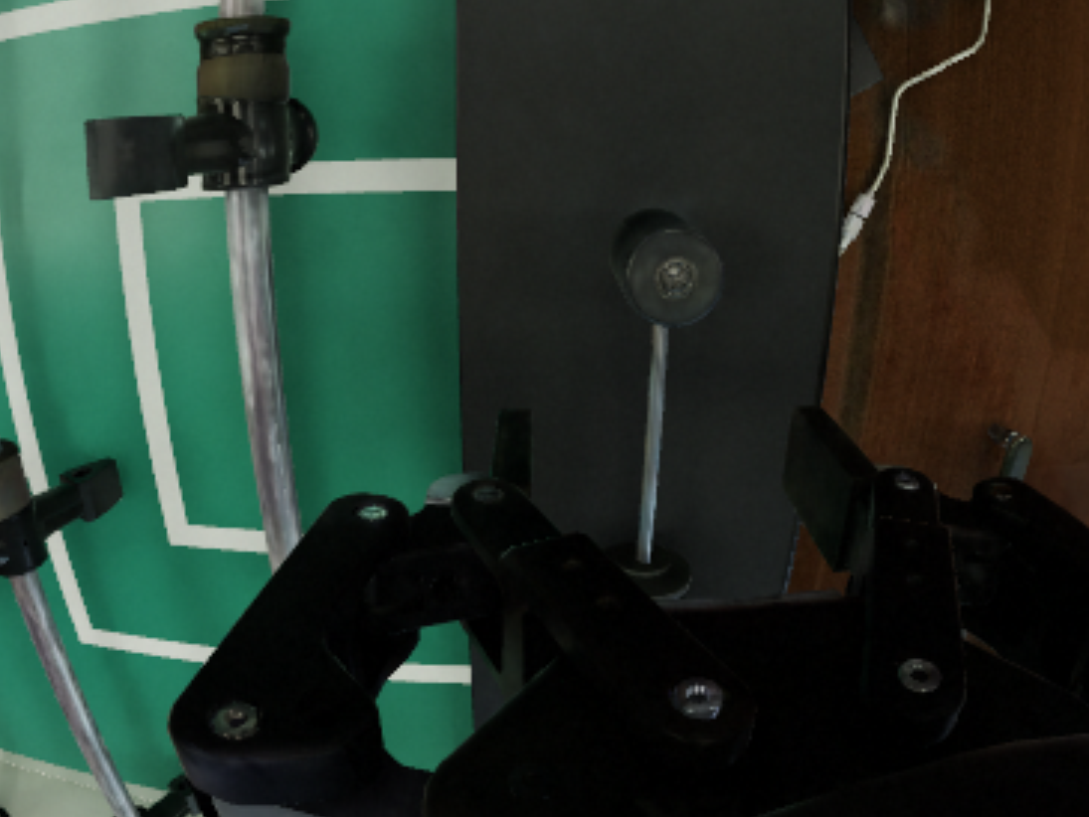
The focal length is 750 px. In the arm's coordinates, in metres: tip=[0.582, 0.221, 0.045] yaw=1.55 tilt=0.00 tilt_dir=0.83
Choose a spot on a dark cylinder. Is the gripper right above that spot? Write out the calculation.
Dark cylinder: at (690, 263)
Spot straight below the gripper: (627, 359)
Offset right in the picture ≈ 0.010 m
Offset up in the picture ≈ 0.036 m
Picture right, in the arm's axes = (cos(yaw), sin(yaw)) = (cos(1.55), sin(1.55)) = (0.021, 1.000)
Picture up, in the arm's axes = (-sin(yaw), cos(yaw)) = (-1.000, 0.021)
Move = offset right × picture right + offset up × picture up = 0.010 × (0.021, 1.000) + 0.036 × (-1.000, 0.021) = (-0.036, 0.011) m
Target = tip + move = (0.582, 0.221) + (-0.036, 0.011) = (0.546, 0.232) m
Distance to move = √((-0.036)² + 0.011²) = 0.038 m
Lined up (within 0.02 m)? 0.038 ≥ 0.02, so no
